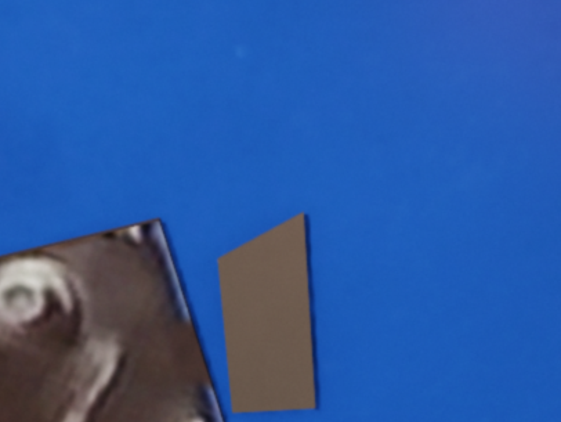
Point (x=47, y=350) is at a depth of 19.4 cm.
The distance from the camera to the flat four-sided plate at (x=268, y=371) is 19.6 cm.
The image puts point (x=158, y=406) at a depth of 19.8 cm.
A string stretched from point (x=8, y=357) to the flat four-sided plate at (x=268, y=371) would measure 4.9 cm.
